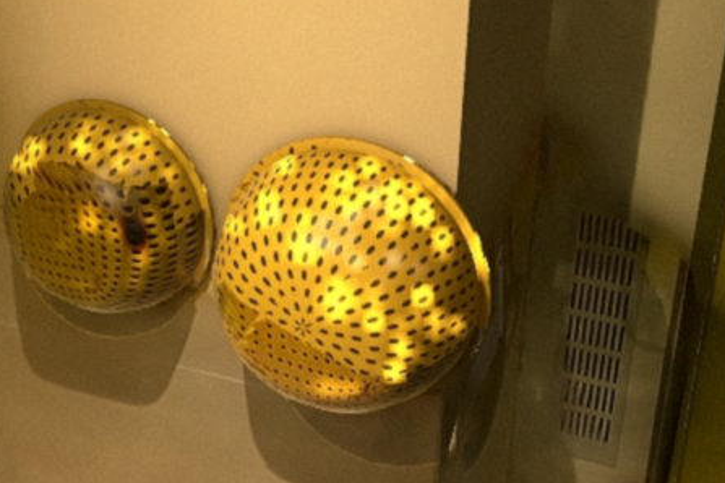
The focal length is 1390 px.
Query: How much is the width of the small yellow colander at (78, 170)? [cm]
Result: about 17.5 centimetres
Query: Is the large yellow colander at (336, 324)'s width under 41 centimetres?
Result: yes
